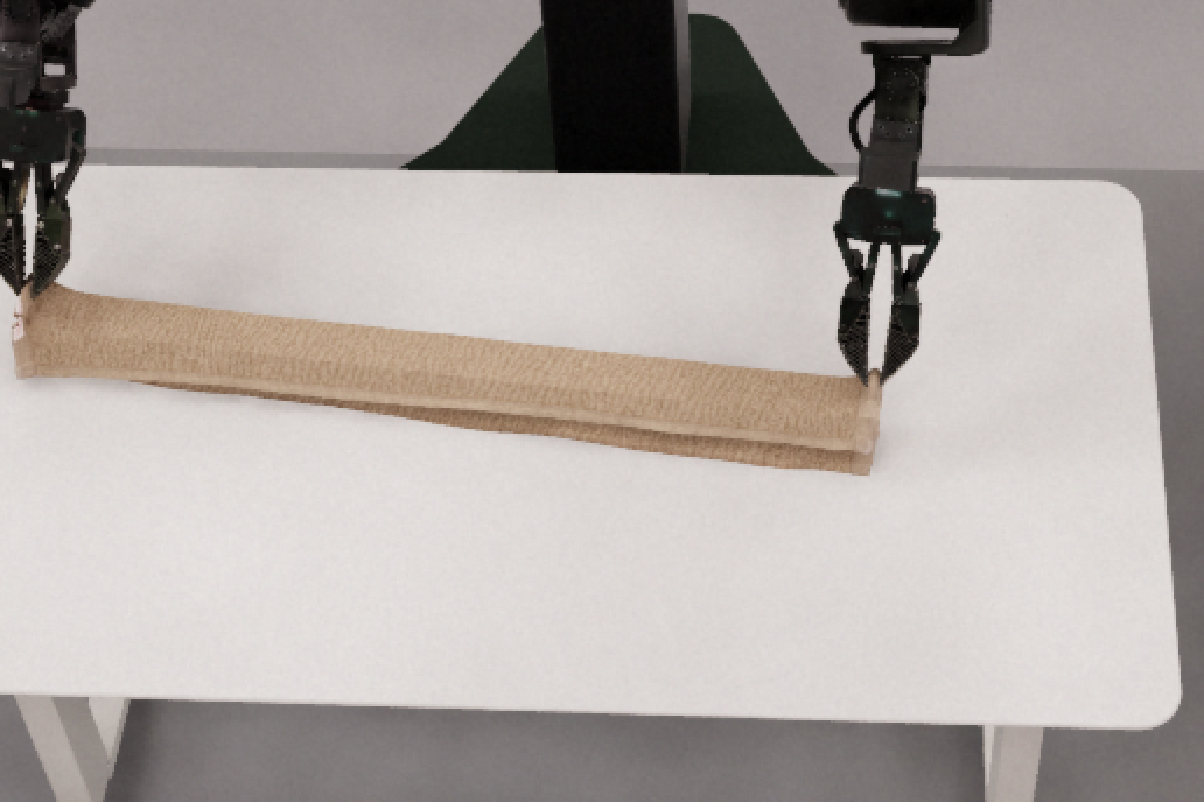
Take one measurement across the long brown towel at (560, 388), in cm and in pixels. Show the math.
Actual span ≈ 79.2 cm
Opposite edges: (12, 326), (879, 424)
Apparent span = √((879 - 12)² + (424 - 326)²) = 873 px
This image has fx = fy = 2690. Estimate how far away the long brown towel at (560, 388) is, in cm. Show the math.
Depth = focal length × actual span / apparent span = 2690 × 79.2 / 873 = 244.0 cm
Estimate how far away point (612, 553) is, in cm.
231.8
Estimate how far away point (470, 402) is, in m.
2.403
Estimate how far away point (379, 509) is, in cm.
236.0
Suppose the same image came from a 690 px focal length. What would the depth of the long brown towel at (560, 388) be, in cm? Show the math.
Depth = focal length × actual span / apparent span = 690 × 79.2 / 873 = 62.6 cm
